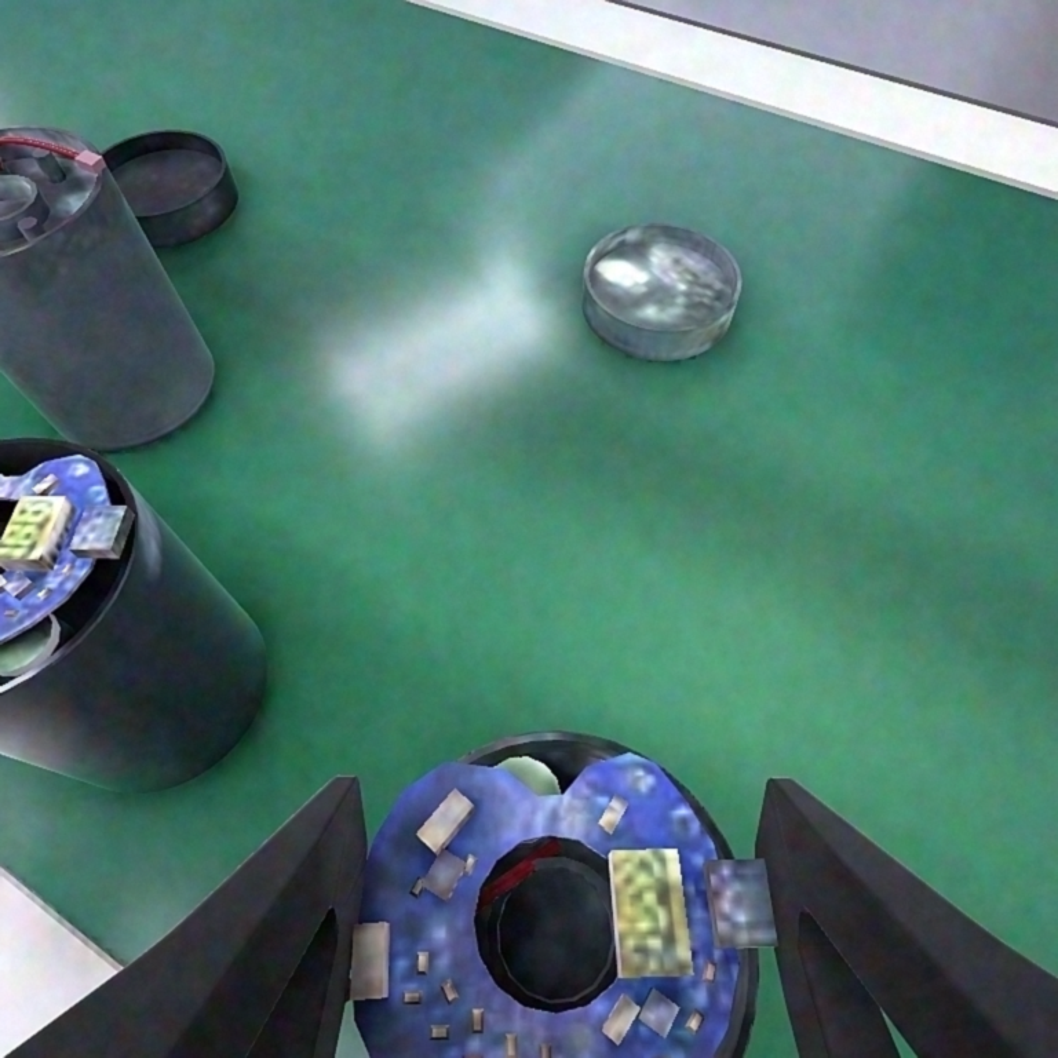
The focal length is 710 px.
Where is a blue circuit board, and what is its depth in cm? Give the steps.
Location: (688, 897)
Edges: (360, 905), (771, 905)
Size in pixels = 771 - 360 = 411 px
True size: about 5.2 cm
Distance = focal length * true size / size in pixels = 710 * 5.2 / 411 = 9.0 cm
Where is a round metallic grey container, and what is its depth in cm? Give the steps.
Location: (692, 284)
Edges: (582, 280), (736, 302)
Size in pixels = sqrt((736 - 582)^2 + (302 - 280)^2) = 156 px
True size: about 5.7 cm
Distance = focal length * true size / size in pixels = 710 * 5.7 / 156 = 25.9 cm
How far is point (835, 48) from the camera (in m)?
0.364
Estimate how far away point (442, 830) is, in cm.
9.2
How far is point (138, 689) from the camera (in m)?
0.147
